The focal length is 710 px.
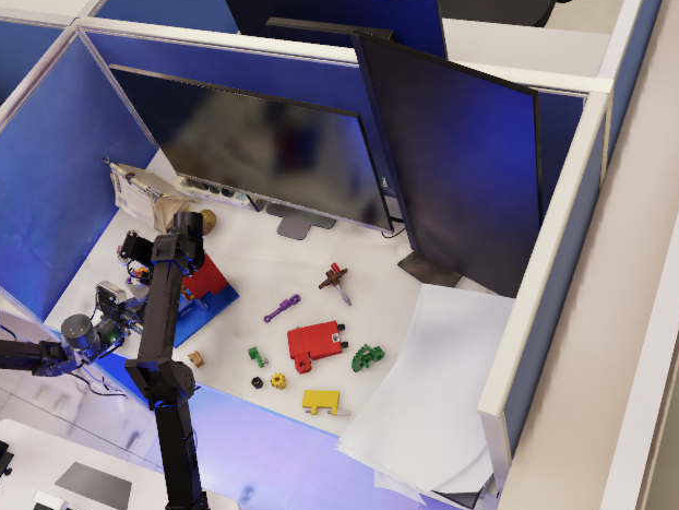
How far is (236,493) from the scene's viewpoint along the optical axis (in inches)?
88.30

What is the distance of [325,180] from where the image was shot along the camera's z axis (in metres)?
1.499

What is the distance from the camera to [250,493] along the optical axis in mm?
2232

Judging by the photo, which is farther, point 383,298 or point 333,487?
point 333,487

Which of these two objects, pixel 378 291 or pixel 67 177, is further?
pixel 67 177

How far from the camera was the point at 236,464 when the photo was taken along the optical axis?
7.523 feet

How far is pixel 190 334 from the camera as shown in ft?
5.565

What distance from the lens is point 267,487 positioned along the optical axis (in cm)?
222.7

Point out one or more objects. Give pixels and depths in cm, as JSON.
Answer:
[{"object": "large black monitor", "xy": [192, 123], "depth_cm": 156.1}, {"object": "red rectangular block", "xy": [299, 344], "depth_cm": 159.1}]

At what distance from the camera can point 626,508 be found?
3.433 ft

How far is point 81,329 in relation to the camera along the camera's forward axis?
145.0 centimetres

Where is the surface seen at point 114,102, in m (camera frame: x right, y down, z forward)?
(-0.596, -0.404, 1.884)

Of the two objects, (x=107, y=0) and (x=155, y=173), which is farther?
(x=155, y=173)

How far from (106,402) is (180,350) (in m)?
1.007

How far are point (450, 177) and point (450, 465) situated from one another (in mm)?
515

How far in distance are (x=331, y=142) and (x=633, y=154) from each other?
0.606 m

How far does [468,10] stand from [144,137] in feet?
3.921

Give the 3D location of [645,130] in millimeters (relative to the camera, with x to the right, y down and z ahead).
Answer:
(621, -252, 1449)
